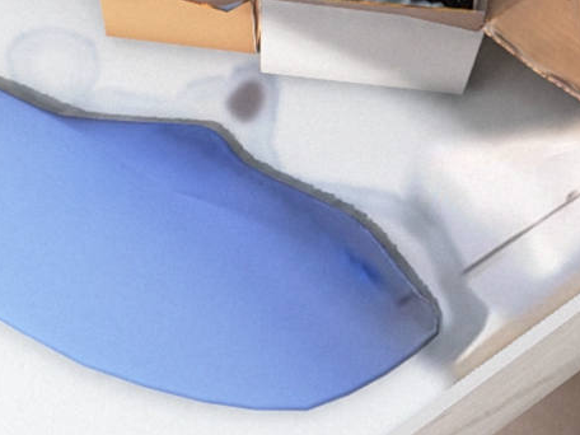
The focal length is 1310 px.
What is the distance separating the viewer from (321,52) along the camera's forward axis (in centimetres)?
49.8

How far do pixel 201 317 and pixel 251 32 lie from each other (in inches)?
4.43

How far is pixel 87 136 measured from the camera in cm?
49.3

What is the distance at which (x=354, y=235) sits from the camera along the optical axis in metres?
0.488

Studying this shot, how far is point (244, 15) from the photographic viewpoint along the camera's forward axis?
494mm

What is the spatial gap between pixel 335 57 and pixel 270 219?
2.69 inches

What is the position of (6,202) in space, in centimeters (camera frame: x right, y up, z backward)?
(-10.3, 0.6, -48.4)

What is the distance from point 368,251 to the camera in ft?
1.595

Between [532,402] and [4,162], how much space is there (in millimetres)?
928

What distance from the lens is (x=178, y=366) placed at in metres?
0.470

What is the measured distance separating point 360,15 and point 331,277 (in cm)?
9.6

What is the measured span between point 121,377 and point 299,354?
0.207 ft

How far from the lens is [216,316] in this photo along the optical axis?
0.473 meters

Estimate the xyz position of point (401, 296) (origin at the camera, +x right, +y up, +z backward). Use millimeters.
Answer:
(41, -29, -482)

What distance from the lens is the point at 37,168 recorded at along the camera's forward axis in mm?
488

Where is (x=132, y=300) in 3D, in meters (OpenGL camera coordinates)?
(-0.056, -0.029, -0.474)

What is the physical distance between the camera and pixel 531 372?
974 millimetres

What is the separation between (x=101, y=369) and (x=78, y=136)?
87mm
